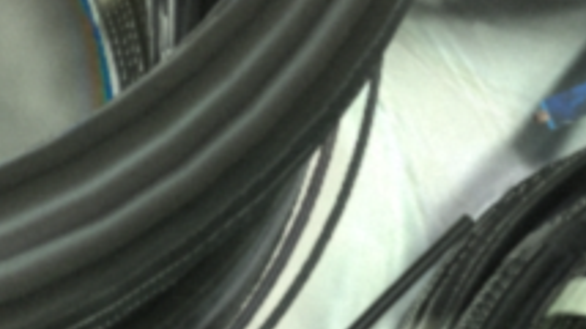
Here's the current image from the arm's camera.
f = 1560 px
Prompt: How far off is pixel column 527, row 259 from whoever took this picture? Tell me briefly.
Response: Around 0.421 metres.

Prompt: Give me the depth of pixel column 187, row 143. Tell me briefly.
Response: About 0.180 metres from the camera.

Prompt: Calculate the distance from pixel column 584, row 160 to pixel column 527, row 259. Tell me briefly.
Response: About 0.065 metres, straight-line.

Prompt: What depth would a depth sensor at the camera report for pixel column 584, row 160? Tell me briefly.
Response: Somewhere near 0.475 metres.

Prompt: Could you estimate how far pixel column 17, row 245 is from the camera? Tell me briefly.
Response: 0.169 metres from the camera.

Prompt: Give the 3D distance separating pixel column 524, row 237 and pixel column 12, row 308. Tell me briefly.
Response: About 0.298 metres, straight-line.

